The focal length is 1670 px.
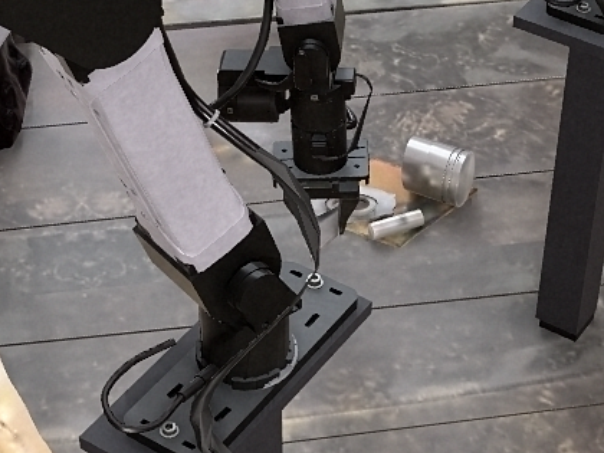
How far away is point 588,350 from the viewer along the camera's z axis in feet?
6.017

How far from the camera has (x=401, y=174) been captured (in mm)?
1999

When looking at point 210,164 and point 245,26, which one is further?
point 245,26

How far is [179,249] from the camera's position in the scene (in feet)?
3.401

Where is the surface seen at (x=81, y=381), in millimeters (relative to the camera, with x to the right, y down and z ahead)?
(-237, 167, 1799)

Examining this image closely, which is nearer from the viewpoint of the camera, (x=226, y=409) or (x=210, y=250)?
(x=210, y=250)

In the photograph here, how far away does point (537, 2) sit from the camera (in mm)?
1541

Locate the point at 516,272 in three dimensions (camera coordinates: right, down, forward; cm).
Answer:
(24.9, 5.3, 193.1)

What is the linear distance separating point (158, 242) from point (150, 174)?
8.9 centimetres

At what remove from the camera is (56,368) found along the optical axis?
1814 millimetres

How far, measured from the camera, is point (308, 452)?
1722mm

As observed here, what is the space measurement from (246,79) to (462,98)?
63.6 cm

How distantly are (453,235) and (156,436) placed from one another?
3.000 feet

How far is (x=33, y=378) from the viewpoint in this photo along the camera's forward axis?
1.803 meters

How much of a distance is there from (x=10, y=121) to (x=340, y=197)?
1.756 ft

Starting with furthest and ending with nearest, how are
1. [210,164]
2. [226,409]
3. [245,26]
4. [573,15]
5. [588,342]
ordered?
[245,26]
[588,342]
[573,15]
[226,409]
[210,164]

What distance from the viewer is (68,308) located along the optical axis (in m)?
1.886
